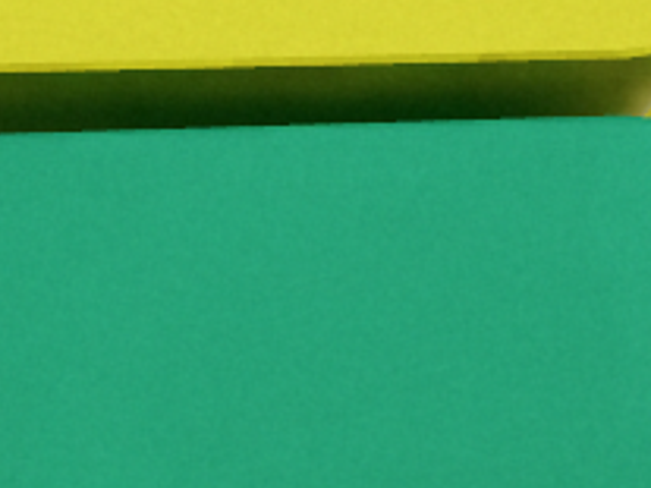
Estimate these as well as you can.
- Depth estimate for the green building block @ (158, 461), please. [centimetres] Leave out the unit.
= 7.2
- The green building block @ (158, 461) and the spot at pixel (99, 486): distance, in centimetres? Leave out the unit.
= 0.4
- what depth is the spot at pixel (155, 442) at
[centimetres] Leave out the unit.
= 7.2
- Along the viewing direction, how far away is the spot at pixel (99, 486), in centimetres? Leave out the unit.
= 7.2
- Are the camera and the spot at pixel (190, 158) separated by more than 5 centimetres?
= yep
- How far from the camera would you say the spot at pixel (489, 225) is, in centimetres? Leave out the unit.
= 7.5
